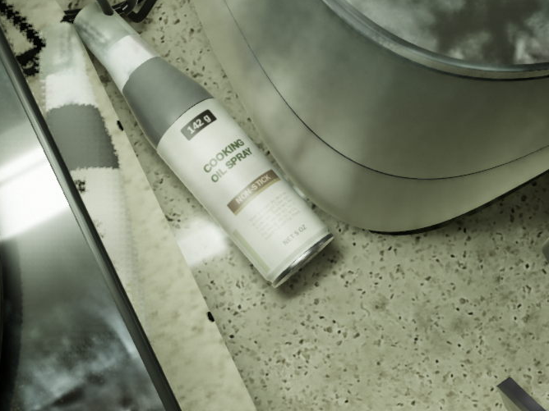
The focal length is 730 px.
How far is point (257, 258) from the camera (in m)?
0.473
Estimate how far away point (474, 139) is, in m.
0.289
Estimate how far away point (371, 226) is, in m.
0.485
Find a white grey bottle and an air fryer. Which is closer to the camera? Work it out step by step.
White grey bottle: at (160, 102), depth ≈ 46.9 cm
Air fryer: at (410, 206), depth ≈ 41.6 cm
Comparison: 41.6 < 46.9
Closer to the camera: air fryer
